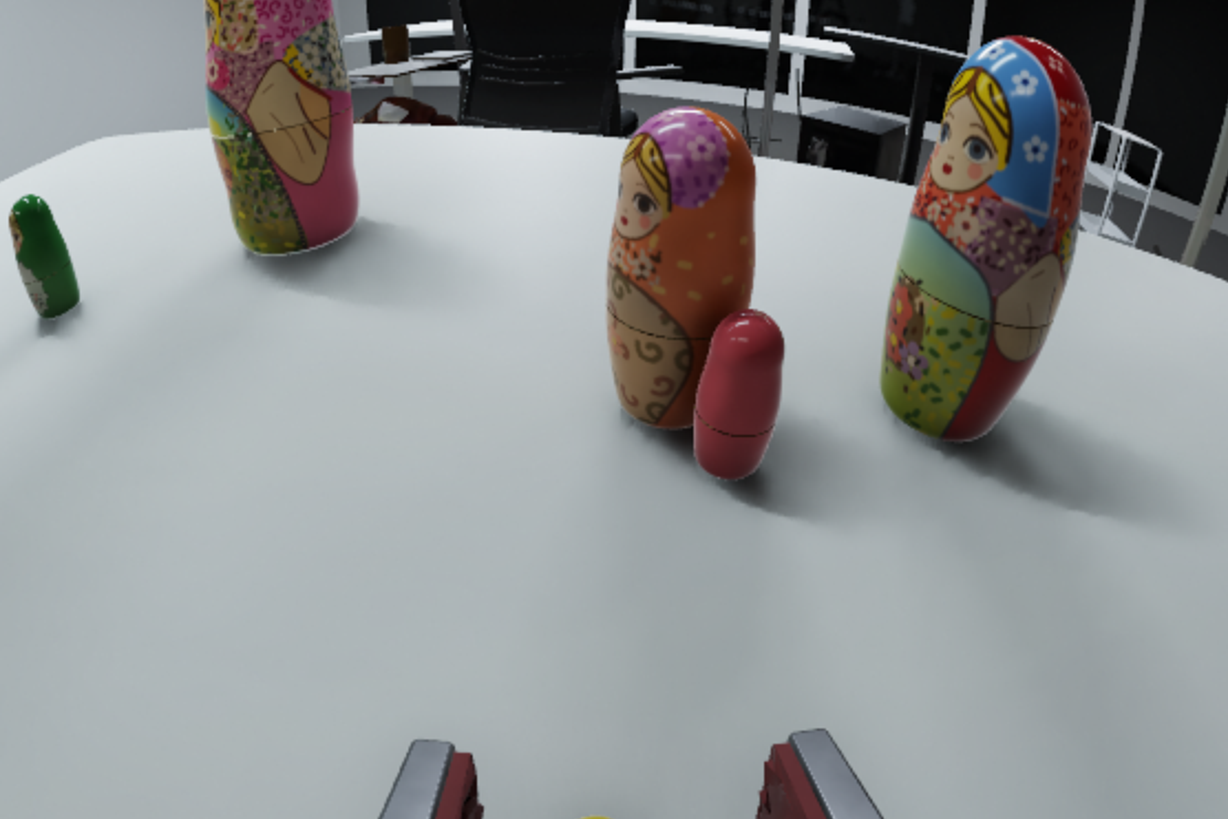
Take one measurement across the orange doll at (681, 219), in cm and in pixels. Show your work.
Physical span ≈ 5.9 cm
Edge pixels: (678, 337), (684, 106)
Span in the image = sqrt((684 - 678)^2 + (337 - 106)^2) = 231 px
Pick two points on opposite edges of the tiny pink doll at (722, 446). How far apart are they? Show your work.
Physical span ≈ 1.9 cm
Edge pixels: (693, 442), (764, 454)
Span in the image = sqrt((764 - 693)^2 + (454 - 442)^2) = 72 px
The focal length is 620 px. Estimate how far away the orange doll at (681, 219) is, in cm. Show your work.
Distance from the camera = focal length * physical span / span in the image = 620 * 5.9 / 231 = 15.8 cm
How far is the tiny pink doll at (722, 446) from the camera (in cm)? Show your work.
Distance from the camera = focal length * physical span / span in the image = 620 * 1.9 / 72 = 16.4 cm
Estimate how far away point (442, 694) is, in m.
0.115
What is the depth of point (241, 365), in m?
0.215
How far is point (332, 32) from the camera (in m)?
0.263
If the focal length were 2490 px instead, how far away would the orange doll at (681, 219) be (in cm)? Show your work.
Distance from the camera = focal length * physical span / span in the image = 2490 * 5.9 / 231 = 63.6 cm
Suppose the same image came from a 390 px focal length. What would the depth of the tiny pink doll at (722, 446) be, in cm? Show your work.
Distance from the camera = focal length * physical span / span in the image = 390 * 1.9 / 72 = 10.3 cm
